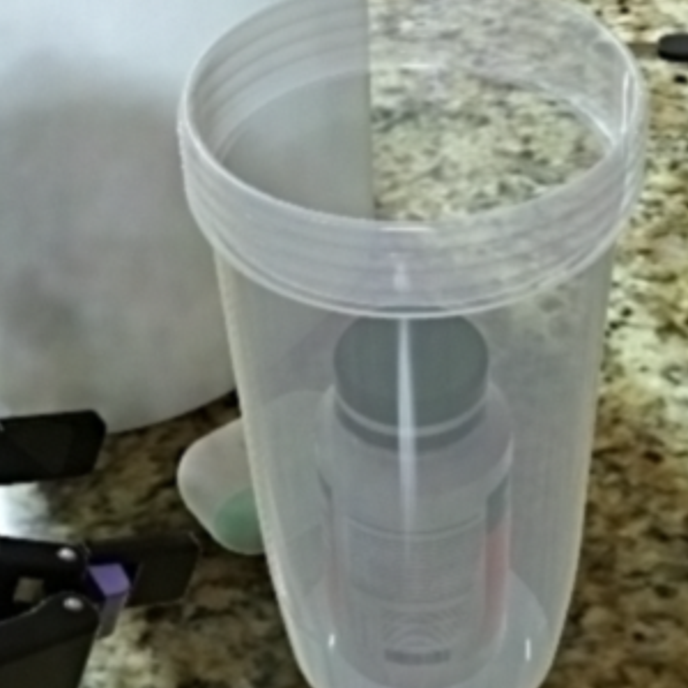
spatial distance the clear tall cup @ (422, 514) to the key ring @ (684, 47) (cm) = 38
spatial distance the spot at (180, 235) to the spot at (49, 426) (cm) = 7
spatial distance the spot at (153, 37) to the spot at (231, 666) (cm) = 18
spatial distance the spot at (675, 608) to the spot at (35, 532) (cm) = 20
